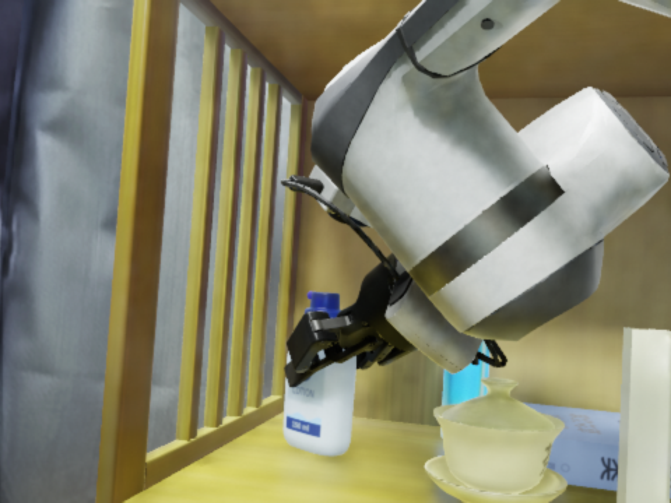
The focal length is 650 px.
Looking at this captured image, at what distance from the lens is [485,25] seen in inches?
10.80

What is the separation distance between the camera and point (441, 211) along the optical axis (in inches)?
13.11

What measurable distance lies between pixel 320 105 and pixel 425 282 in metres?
0.113

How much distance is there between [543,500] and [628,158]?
0.233 m

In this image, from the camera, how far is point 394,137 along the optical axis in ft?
1.096

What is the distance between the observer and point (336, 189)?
478mm

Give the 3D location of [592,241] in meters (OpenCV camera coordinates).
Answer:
(0.133, -0.005, 0.341)

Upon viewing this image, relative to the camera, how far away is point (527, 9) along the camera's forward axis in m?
0.267

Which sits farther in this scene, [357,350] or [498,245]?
[357,350]

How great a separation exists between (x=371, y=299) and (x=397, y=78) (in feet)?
0.723

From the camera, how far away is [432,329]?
42.2 centimetres

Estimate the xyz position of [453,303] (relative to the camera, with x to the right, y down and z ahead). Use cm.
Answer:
(6.3, 2.8, 34.8)

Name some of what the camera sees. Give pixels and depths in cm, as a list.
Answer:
- slim white carton (636, 454): 46.2 cm
- white bottle (323, 394): 57.4 cm
- cream tea cup (517, 461): 44.5 cm

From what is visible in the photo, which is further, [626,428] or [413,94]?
[626,428]

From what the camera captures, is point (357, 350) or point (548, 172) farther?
point (357, 350)

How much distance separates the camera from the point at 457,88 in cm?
33.8

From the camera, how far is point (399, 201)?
1.124ft

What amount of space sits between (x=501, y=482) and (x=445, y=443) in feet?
0.158
